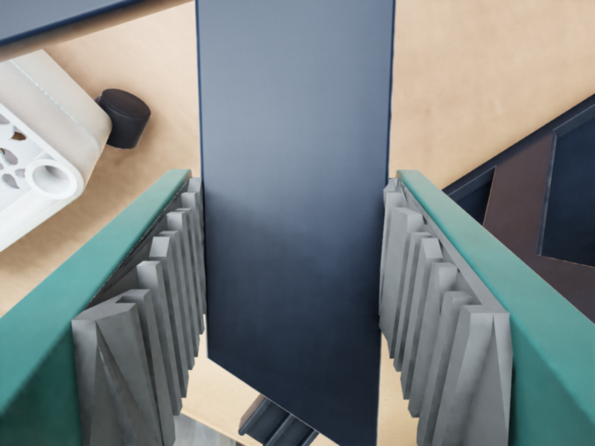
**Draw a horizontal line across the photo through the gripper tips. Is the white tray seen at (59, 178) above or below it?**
In the photo, the white tray seen at (59, 178) is above the gripper tips.

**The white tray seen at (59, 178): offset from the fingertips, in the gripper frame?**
The gripper should go 100 mm to the left, 20 mm down and 95 mm forward.

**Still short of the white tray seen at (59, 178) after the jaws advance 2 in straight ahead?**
yes

